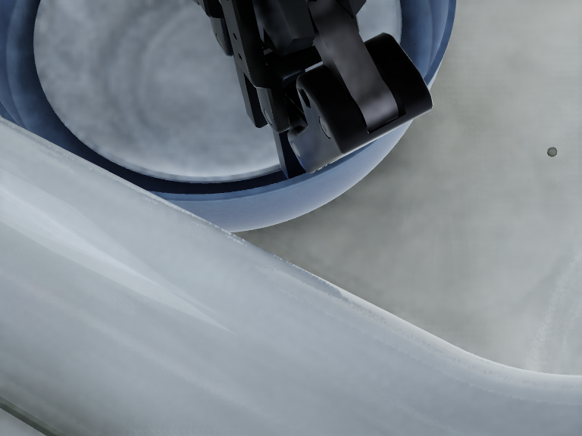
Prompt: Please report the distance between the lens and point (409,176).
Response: 44.4 centimetres

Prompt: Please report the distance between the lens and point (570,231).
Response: 42.8 centimetres

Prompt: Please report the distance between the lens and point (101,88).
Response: 45.0 centimetres

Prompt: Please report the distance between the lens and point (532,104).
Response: 45.4 centimetres

